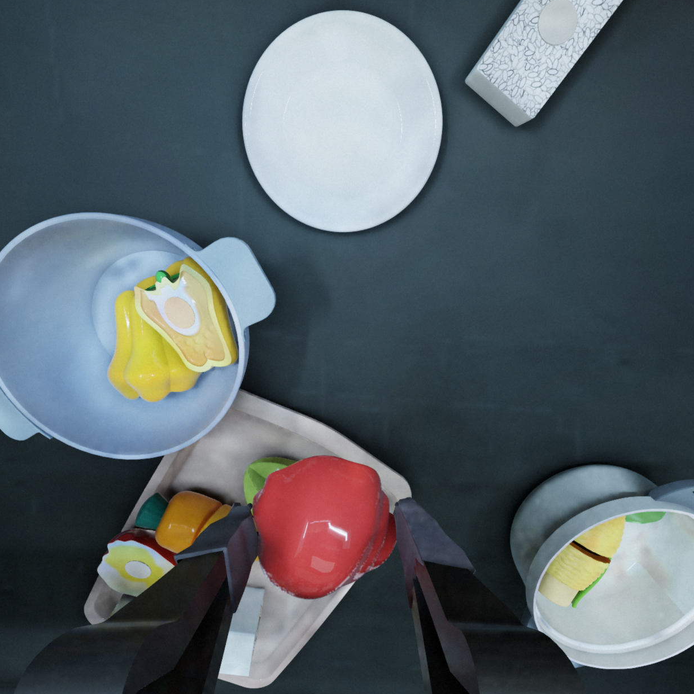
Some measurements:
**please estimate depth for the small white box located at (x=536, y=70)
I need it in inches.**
7.6in

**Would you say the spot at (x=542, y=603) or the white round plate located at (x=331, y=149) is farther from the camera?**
the spot at (x=542, y=603)

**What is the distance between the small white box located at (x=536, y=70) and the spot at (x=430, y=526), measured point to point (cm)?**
20.4cm

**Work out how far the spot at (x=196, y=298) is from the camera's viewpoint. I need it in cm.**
20.6cm

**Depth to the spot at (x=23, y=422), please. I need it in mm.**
206mm

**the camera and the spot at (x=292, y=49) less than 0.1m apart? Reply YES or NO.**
NO

